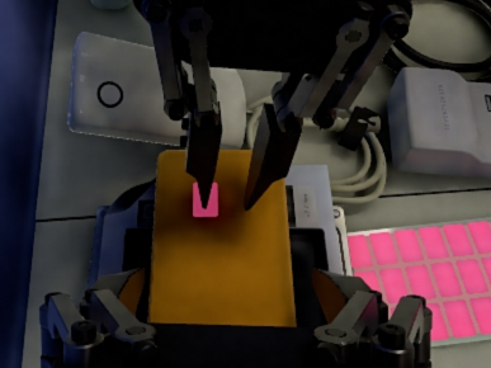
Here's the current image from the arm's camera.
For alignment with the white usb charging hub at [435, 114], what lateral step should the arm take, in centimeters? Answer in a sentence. The lateral shift required before the jaws line up with the white usb charging hub at [435, 114] is 12.6 centimeters to the right.
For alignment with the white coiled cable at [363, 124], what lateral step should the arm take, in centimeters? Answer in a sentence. The lateral shift required before the jaws line up with the white coiled cable at [363, 124] is 8.8 centimeters to the right.
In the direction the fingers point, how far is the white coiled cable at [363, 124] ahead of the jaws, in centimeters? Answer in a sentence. The gripper's remaining advance to be level with the white coiled cable at [363, 124] is 7.2 centimeters.
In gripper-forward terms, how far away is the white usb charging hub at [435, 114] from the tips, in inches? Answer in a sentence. In the gripper's forward direction, the gap from the tips to the white usb charging hub at [435, 114] measures 2.3 inches.
